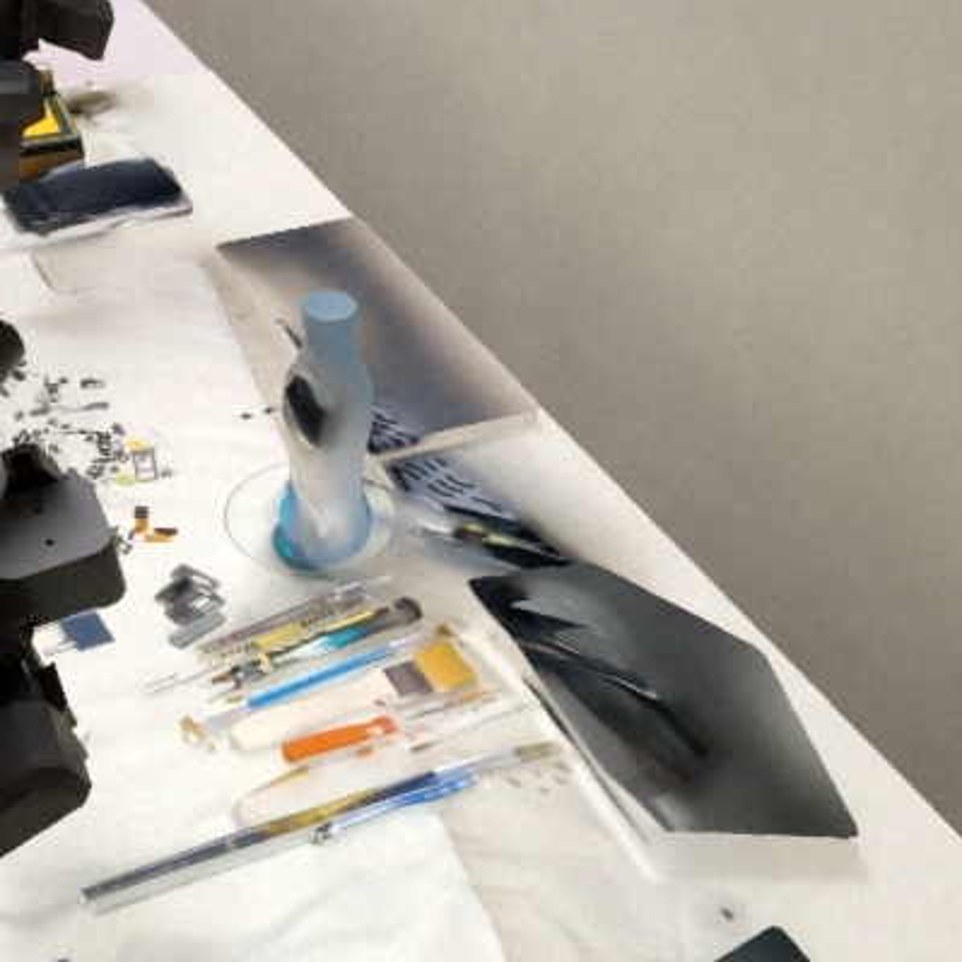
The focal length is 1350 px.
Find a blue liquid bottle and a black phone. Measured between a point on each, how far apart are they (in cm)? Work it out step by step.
Blue liquid bottle: at (341, 399), depth ≈ 76.5 cm
Black phone: at (138, 184), depth ≈ 116.5 cm
Offset in the image plane ≈ 29.0 cm
Depth offset = 116.5 − 76.5 = 40.0 cm
Distance = √(offset in the image plane² + depth offset²) = √(29.0² + 40.0²) = 49.4 cm
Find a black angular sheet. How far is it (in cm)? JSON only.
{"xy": [671, 719], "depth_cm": 72.6}
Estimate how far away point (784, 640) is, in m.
1.09
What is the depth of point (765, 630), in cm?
110.7
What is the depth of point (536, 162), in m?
1.21
